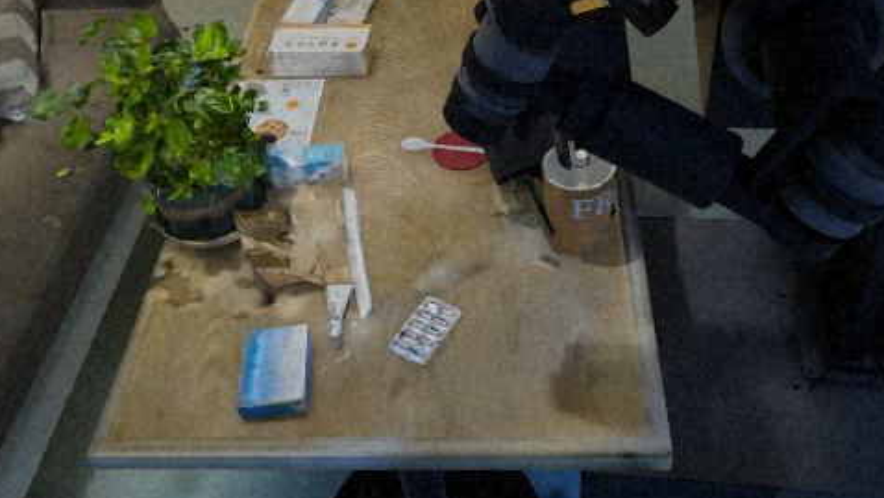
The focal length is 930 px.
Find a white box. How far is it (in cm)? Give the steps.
Position in the image: (350, 56)
Edges: (264, 50), (374, 50)
Size in the image = 374 − 264 = 110 px
Actual size ≈ 17.6 cm
Depth = focal length × actual size ÷ size in the image = 930 × 17.6 ÷ 110 = 148.8 cm
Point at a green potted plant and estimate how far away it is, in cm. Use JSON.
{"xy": [211, 136], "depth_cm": 116.8}
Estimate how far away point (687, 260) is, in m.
1.672
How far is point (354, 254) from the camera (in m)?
1.212
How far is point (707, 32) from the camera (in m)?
1.072
